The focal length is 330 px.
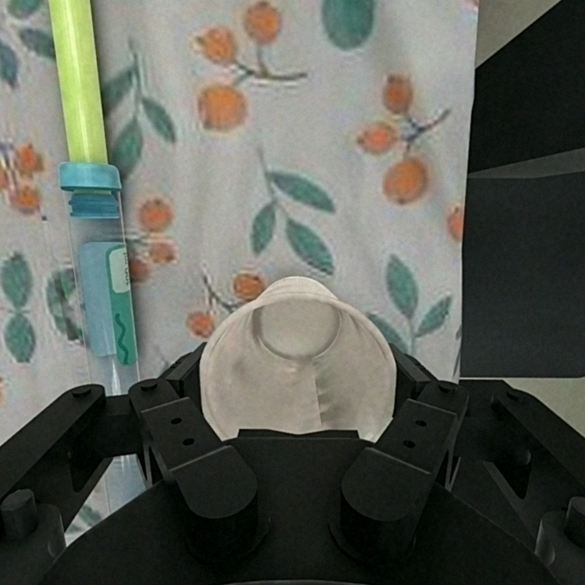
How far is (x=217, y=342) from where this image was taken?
4.98 inches

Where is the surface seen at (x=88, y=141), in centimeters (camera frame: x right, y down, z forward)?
(-11.5, -8.5, 18.8)

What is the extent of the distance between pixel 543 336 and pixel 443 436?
942 millimetres

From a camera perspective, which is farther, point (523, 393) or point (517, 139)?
point (517, 139)

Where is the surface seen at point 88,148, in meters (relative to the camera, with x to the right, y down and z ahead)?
(-0.115, -0.081, 0.188)

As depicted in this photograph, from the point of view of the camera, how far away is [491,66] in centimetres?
42.4

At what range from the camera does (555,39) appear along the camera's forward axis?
319 mm

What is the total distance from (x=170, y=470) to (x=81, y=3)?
0.772ft

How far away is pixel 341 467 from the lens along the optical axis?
73 millimetres

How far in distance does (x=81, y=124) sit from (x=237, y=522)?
21.4 centimetres

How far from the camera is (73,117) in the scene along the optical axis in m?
0.18

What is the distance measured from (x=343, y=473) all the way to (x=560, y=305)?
0.96 m

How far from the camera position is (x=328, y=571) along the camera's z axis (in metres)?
0.05

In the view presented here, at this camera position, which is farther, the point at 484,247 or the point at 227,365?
the point at 484,247

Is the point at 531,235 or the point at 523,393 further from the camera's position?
the point at 531,235

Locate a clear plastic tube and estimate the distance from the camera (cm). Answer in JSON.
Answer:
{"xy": [102, 308], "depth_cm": 20.4}

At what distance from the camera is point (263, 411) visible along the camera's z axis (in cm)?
16.0

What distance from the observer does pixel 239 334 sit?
17.1 cm
